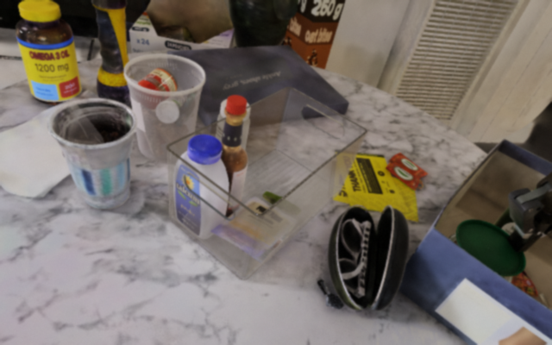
In camera coordinates, the clear plastic tray near [270, 145] has a depth of 673 mm.
The length of the supplement jar near [51, 65] is about 134 mm.
The longest measurement of the container near [81, 145] is around 142 mm.
The container near [81, 145] has a width of 96 mm.
Checking the container near [81, 145] against the supplement jar near [51, 65], the one with less depth is the container.
